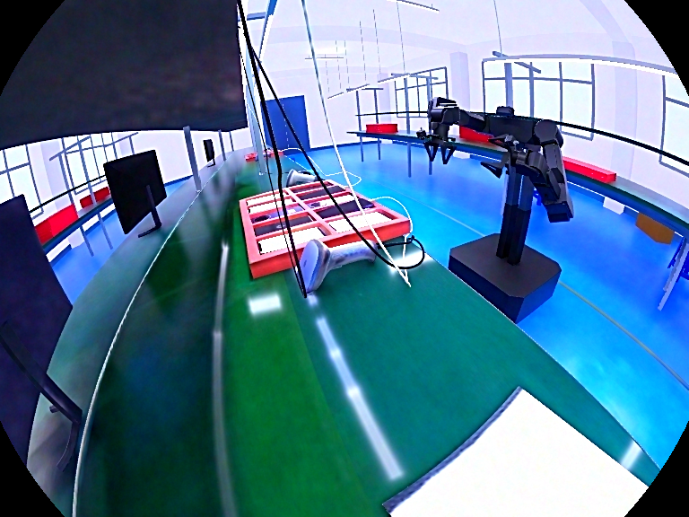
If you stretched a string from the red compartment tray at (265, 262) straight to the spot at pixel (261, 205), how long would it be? approx 44.4 cm
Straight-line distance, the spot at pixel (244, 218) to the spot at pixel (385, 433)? Estimated: 71.7 cm.
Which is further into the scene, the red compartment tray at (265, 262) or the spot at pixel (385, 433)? The red compartment tray at (265, 262) is deeper.
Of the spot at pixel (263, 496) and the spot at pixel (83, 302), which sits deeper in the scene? The spot at pixel (83, 302), by depth.
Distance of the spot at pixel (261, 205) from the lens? 90.3 cm or so.
